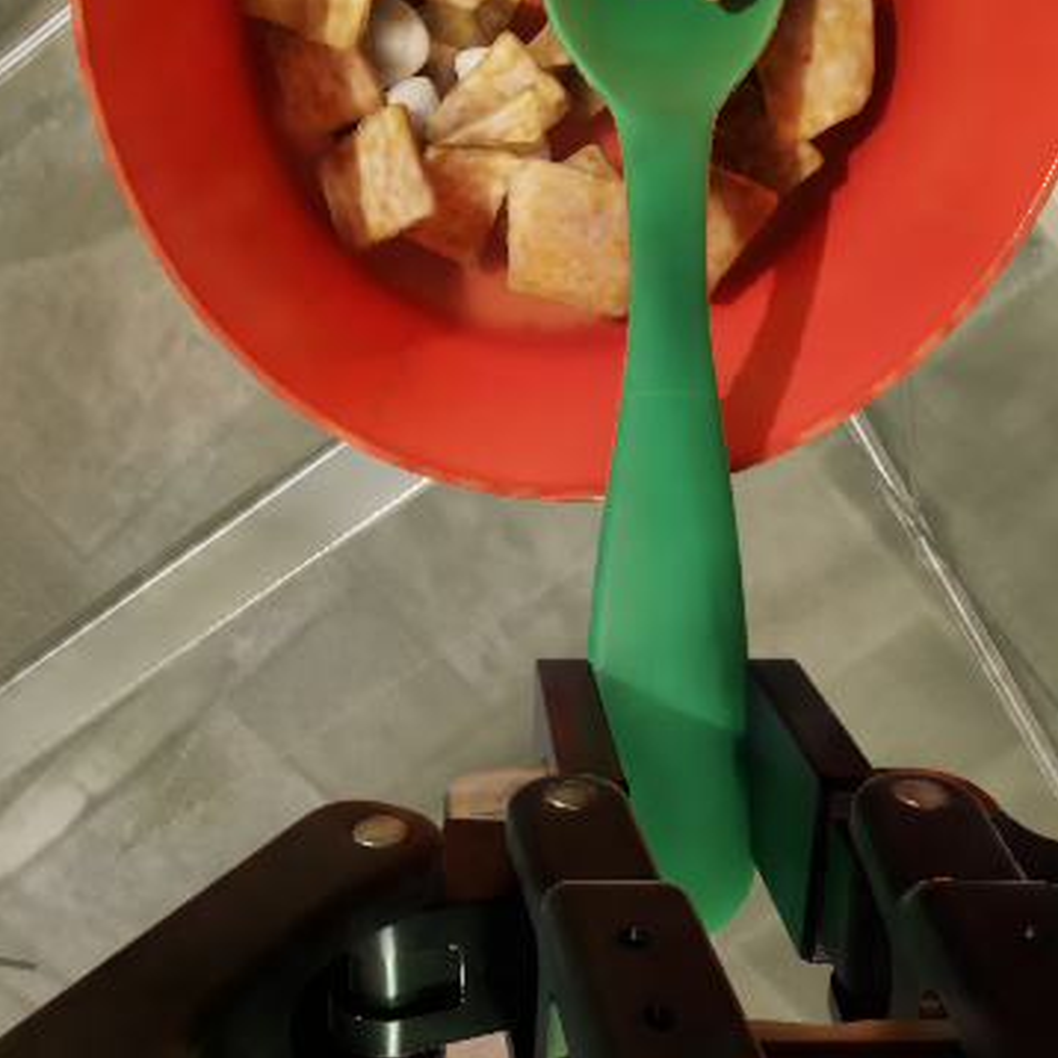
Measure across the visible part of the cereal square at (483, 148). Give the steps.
Real size ≈ 3.0 cm
Edge pixels: (431, 249), (532, 56)
Size in the image = sqrt((532 - 431)^2 + (249 - 56)^2) = 218 px
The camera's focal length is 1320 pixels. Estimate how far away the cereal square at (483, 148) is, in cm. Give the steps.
Distance from the camera = focal length * real size / size in the image = 1320 * 3.0 / 218 = 18.2 cm
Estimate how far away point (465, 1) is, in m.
0.180
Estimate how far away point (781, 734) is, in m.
0.149
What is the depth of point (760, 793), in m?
0.157
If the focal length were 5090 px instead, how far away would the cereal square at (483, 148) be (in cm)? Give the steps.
Distance from the camera = focal length * real size / size in the image = 5090 * 3.0 / 218 = 70.0 cm
